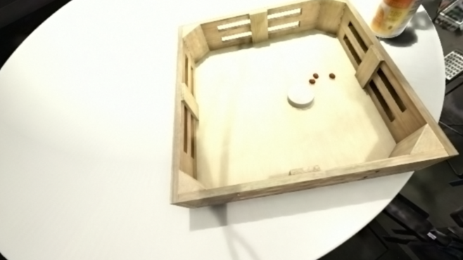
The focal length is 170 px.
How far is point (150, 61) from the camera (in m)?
0.34
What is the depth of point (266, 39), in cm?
32.1
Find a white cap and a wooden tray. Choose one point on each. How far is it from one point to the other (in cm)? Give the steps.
White cap: pixel (295, 98), depth ≈ 25.2 cm
Wooden tray: pixel (261, 157), depth ≈ 23.1 cm
Offset in the image plane ≈ 10.2 cm
Depth offset = 25.2 - 23.1 = 2.1 cm
Total distance = sqrt(offset in the image plane^2 + depth offset^2) = sqrt(10.2^2 + 2.1^2) = 10.4 cm
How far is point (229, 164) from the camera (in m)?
0.23
